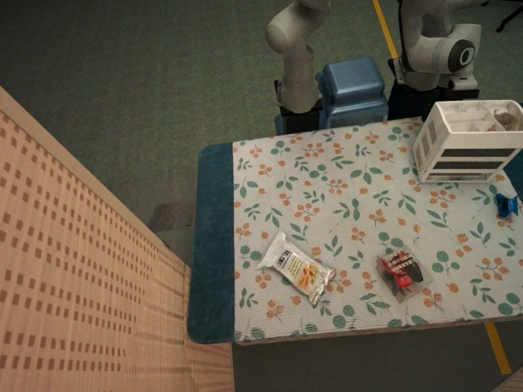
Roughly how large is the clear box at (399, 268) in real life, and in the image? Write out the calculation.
Real size ≈ 13.1 cm
Edges: (389, 253), (417, 293)
Size in pixels = √((417 - 389)² + (293 - 253)²) = 49 px
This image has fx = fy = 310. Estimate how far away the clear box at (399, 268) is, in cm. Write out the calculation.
Distance from the camera = focal length · real size / size in pixels = 310 · 13.1 / 49 = 82.9 cm
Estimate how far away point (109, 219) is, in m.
0.637
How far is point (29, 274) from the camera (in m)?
0.406
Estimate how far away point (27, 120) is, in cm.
46.5
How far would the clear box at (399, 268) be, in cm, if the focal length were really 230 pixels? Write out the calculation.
Distance from the camera = focal length · real size / size in pixels = 230 · 13.1 / 49 = 61.5 cm
